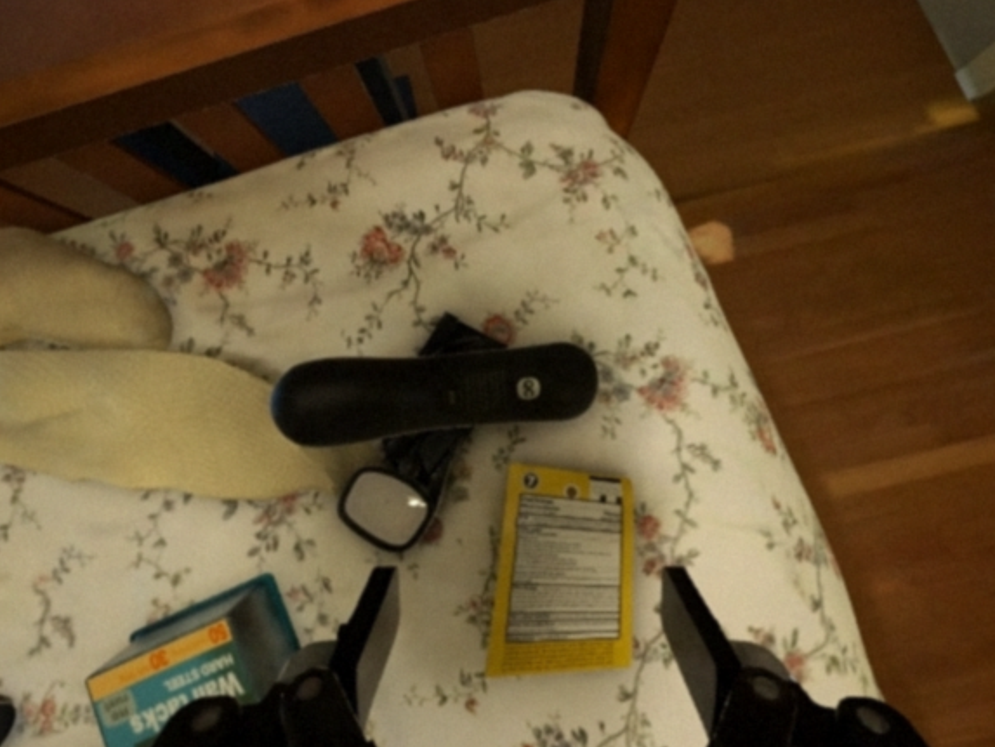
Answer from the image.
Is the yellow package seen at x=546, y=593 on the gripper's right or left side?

Pretty sure it's right.

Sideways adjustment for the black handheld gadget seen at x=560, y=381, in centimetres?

Maybe 2.3 centimeters right.

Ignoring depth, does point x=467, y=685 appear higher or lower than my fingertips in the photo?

Point x=467, y=685 is lower in the photo.

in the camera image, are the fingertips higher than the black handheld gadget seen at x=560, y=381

No.

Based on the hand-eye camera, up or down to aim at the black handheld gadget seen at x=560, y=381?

Nudge it up.

